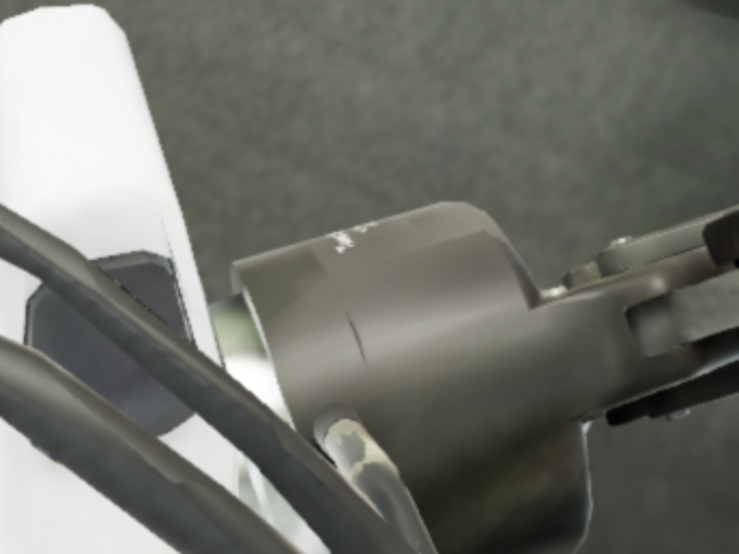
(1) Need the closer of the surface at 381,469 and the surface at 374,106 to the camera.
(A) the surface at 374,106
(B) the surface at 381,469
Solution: B
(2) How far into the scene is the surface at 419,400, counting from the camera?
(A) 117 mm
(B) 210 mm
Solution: B
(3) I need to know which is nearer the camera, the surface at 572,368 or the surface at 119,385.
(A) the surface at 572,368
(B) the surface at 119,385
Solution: B
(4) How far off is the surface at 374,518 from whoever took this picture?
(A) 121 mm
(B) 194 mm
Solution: A
